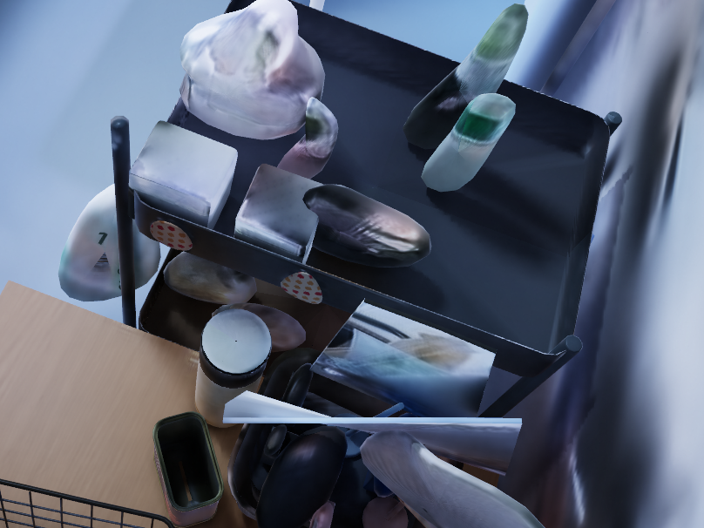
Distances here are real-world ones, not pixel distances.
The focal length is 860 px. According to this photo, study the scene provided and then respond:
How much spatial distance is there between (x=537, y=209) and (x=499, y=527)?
0.42 metres

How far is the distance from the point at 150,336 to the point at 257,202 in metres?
0.31

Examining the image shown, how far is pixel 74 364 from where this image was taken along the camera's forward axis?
0.97 metres

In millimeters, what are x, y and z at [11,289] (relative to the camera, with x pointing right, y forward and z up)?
(-399, 999, -30)

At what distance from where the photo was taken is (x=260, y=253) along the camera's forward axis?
0.78 metres

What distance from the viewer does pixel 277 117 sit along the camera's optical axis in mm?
803

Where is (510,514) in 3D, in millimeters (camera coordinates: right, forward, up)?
(107, 592, -170)

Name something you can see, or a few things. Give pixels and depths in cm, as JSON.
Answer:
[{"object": "flat rectangular slab", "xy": [440, 360], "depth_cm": 74.7}, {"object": "white box-shaped container", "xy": [199, 185], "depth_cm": 76.9}, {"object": "white plastic bag", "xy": [247, 83], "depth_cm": 76.7}]

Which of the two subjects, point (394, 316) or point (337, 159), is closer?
point (394, 316)

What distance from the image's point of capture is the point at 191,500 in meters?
0.93

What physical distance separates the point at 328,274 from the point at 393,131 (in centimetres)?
23.4

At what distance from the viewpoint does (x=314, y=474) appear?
0.81 meters

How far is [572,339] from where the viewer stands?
796 mm

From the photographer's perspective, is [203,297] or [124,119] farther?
[203,297]

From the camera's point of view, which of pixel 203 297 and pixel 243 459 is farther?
pixel 203 297

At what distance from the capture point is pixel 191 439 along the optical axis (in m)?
0.96

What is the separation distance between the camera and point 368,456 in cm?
71.0

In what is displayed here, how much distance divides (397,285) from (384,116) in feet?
0.68
